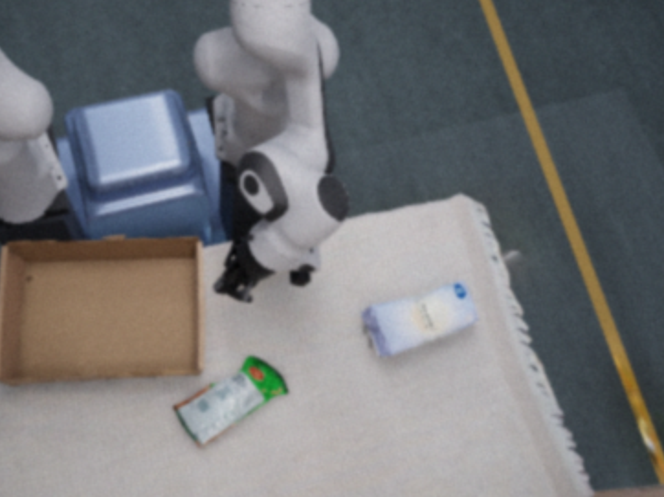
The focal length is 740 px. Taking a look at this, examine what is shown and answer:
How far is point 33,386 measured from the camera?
1.39 m

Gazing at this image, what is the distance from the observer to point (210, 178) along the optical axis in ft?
6.82

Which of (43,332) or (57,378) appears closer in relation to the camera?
(57,378)

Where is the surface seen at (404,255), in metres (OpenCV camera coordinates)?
(0.157, 0.016, 1.598)

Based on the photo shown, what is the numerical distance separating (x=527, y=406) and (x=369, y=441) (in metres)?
0.34

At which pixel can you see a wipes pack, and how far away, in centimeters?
[446,305], 145.7 centimeters

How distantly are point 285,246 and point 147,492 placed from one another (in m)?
0.57

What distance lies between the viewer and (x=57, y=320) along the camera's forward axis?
4.715ft

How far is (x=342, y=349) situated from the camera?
1501 millimetres

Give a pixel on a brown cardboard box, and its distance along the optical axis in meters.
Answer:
(41, 307), 1.442 meters

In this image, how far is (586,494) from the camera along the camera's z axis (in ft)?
4.80

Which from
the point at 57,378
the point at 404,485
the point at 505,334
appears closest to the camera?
the point at 57,378

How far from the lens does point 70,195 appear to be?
6.571 ft

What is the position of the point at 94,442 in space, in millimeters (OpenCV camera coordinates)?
(-444, 364, 1367)

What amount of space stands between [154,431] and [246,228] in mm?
616

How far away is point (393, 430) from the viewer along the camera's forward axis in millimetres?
1455

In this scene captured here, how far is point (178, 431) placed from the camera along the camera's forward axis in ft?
4.58

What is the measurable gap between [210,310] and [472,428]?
58.2 centimetres

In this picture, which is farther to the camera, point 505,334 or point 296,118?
point 505,334
